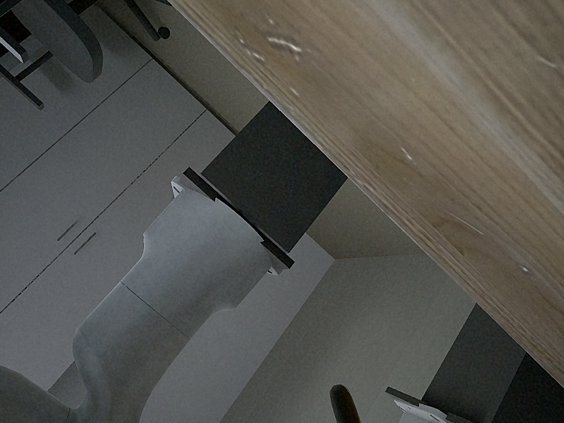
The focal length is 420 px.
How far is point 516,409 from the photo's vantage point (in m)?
0.58

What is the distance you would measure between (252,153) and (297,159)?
2.30 inches

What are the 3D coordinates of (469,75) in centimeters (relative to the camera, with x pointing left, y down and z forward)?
(-7.0, -5.1, 15.8)

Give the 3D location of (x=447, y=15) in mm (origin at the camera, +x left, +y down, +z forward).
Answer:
(-57, -68, 146)

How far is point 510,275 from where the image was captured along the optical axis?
0.791ft

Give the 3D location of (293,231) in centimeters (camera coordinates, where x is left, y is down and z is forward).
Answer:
(-1.4, 2.4, 50.9)

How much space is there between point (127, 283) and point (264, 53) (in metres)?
0.34

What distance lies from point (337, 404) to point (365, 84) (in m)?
0.16

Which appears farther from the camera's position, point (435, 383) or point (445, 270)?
point (435, 383)

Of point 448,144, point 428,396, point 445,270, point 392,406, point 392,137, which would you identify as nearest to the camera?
point 448,144

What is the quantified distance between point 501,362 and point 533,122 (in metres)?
0.57

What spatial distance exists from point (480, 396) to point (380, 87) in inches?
22.59

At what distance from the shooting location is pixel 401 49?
169 millimetres

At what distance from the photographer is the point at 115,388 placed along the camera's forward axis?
1.429 feet

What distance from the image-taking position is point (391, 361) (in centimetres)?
176.9

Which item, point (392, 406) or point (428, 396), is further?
point (392, 406)

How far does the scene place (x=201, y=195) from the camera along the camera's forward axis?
19.81 inches

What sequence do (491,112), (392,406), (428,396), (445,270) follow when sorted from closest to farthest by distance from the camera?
1. (491,112)
2. (445,270)
3. (428,396)
4. (392,406)

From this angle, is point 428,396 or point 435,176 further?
point 428,396

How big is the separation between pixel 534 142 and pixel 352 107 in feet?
0.28

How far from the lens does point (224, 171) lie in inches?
19.36

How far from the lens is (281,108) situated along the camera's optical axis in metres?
0.26

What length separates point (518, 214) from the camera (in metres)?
0.20
